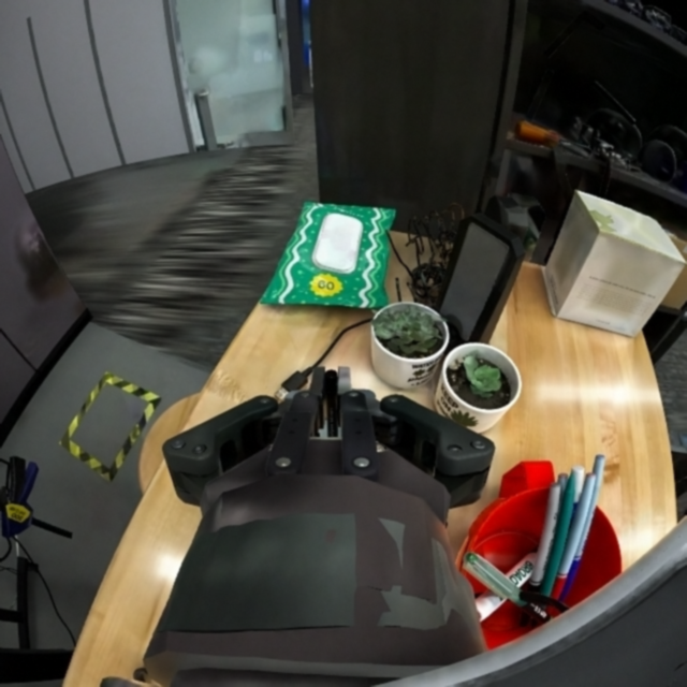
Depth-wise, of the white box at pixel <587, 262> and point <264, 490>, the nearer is point <264, 490>.
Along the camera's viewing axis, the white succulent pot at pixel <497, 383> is 0.31m out.
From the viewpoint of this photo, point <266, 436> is 0.15m away.
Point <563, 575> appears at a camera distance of 0.19m.
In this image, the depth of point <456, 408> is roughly 0.30m.
